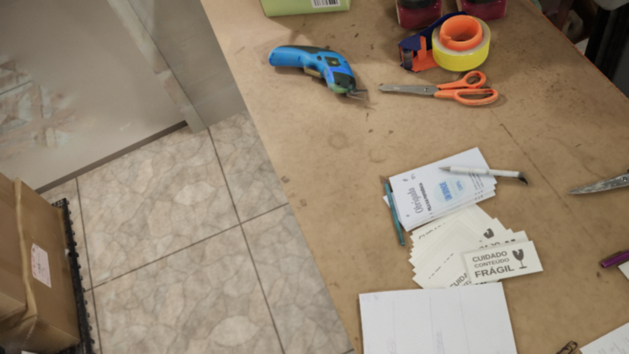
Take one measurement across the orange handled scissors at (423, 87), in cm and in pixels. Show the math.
Physical size ≈ 18.1 cm
Edges: (378, 87), (478, 87)
Apparent size = 478 − 378 = 100 px
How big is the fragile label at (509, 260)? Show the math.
Physical size ≈ 10.2 cm
Edges: (468, 269), (537, 255)
Apparent size = √((537 − 468)² + (269 − 255)²) = 70 px
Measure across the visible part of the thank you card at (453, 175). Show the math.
Physical size ≈ 16.2 cm
Edges: (396, 201), (485, 161)
Apparent size = √((485 − 396)² + (201 − 161)²) = 98 px
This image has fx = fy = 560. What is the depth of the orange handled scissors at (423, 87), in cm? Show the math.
Distance from the camera = focal length × physical size / apparent size = 560 × 18.1 / 100 = 101.4 cm
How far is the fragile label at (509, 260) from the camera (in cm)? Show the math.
Distance from the camera = focal length × physical size / apparent size = 560 × 10.2 / 70 = 81.6 cm
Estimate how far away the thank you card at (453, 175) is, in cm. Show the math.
Distance from the camera = focal length × physical size / apparent size = 560 × 16.2 / 98 = 92.6 cm
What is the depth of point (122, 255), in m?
2.113
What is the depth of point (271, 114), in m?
1.073
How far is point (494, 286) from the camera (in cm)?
80.6
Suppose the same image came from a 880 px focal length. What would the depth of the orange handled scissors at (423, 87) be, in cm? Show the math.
Distance from the camera = focal length × physical size / apparent size = 880 × 18.1 / 100 = 159.3 cm
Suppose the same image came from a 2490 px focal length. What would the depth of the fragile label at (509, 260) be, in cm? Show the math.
Distance from the camera = focal length × physical size / apparent size = 2490 × 10.2 / 70 = 362.8 cm
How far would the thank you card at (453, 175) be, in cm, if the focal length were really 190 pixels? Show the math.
Distance from the camera = focal length × physical size / apparent size = 190 × 16.2 / 98 = 31.4 cm
